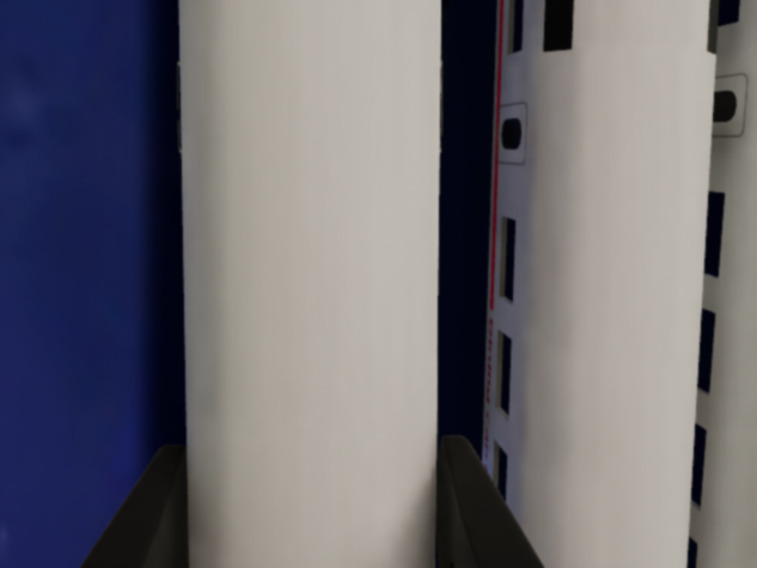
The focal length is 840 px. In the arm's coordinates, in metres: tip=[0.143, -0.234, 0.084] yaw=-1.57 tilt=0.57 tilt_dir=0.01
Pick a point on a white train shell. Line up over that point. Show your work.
White train shell: pixel (591, 151)
Going straight down, the gripper lands at: (322, 355)
Gap right in the picture ≈ 0.044 m
Gap up in the picture ≈ 0.043 m
Picture right, in the arm's axes = (cos(yaw), sin(yaw)) = (cos(-1.57), sin(-1.57)) = (0.001, -1.000)
Picture up, in the arm's axes = (-sin(yaw), cos(yaw)) = (1.000, 0.001)
Move = gap right * picture right + gap up * picture up = 0.044 * (0.001, -1.000) + 0.043 * (1.000, 0.001) = (0.043, -0.044) m
New position = tip + move = (0.143, -0.234) + (0.043, -0.044) = (0.186, -0.278) m
Length of the move = sqrt(0.043^2 + (-0.044)^2) = 0.062 m
Already lined up (within 0.02 m)? 0.062 >= 0.02, so no
